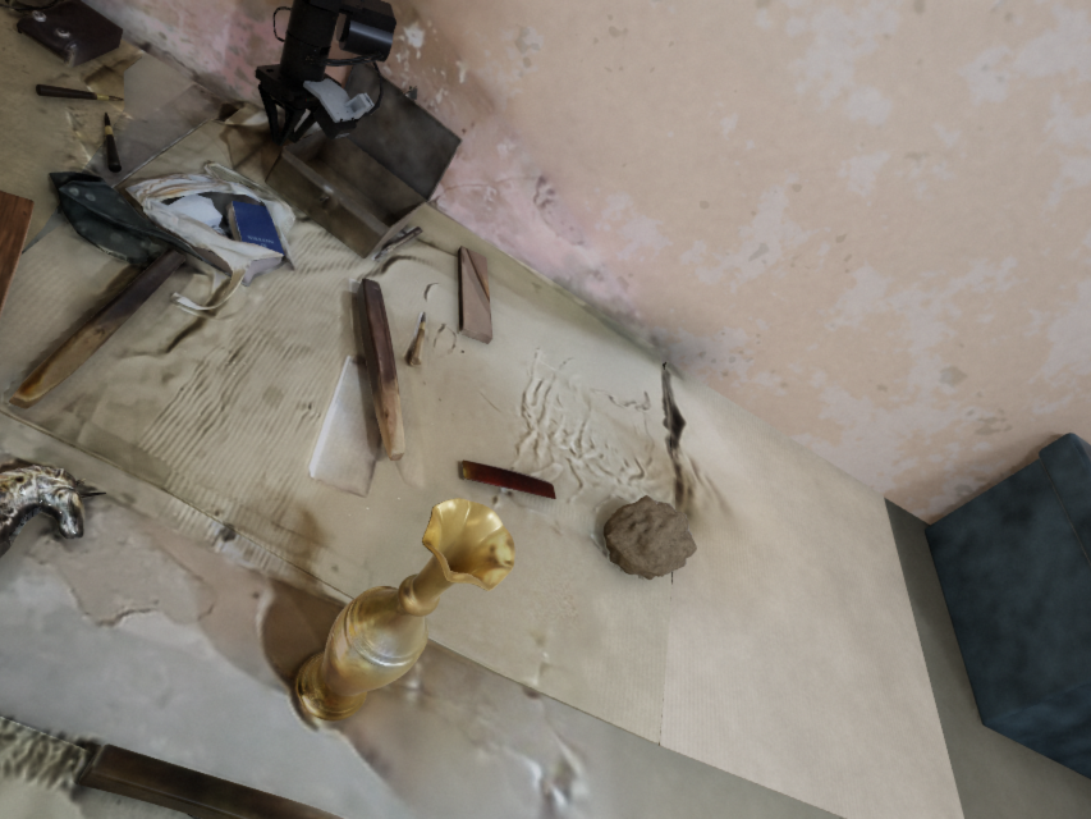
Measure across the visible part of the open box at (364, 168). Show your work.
Actual span ≈ 24.0 cm
Edges: (309, 216), (430, 112)
Span in the image = √((430 − 309)² + (216 − 112)²) = 160 px
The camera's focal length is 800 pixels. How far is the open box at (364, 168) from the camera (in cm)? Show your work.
Depth = focal length × actual span ÷ span in the image = 800 × 24.0 ÷ 160 = 120.0 cm
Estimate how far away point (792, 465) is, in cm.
158.0
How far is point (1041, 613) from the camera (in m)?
1.411
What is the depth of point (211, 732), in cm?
70.9
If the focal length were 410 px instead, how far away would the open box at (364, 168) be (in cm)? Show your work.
Depth = focal length × actual span ÷ span in the image = 410 × 24.0 ÷ 160 = 61.5 cm
